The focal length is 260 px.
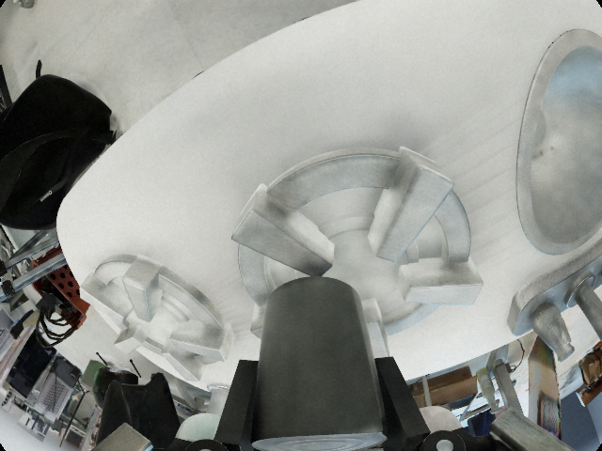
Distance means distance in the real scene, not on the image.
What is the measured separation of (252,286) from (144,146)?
9.9cm

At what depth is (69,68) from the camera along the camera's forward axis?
42.9 cm

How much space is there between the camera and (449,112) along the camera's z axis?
94mm

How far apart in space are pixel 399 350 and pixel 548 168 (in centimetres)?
21.2

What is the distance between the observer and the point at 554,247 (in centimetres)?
12.1

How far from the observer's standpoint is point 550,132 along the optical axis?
14.0cm

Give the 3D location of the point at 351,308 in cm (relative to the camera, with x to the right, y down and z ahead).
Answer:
(1.8, 3.0, 8.9)

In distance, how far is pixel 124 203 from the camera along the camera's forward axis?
13.1 centimetres

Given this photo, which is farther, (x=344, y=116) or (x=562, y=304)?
(x=562, y=304)

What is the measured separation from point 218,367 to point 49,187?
0.58 m

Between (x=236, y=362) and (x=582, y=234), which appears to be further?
(x=236, y=362)

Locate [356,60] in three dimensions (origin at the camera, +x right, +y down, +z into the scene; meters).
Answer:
(0.023, -0.067, 0.088)

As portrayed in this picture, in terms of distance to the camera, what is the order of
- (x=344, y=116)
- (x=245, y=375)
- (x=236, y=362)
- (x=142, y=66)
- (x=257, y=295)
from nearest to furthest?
1. (x=245, y=375)
2. (x=344, y=116)
3. (x=257, y=295)
4. (x=236, y=362)
5. (x=142, y=66)

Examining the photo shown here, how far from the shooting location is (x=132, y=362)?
4.145ft

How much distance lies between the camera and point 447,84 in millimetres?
88

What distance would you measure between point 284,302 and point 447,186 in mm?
76

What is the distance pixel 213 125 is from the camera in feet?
0.35
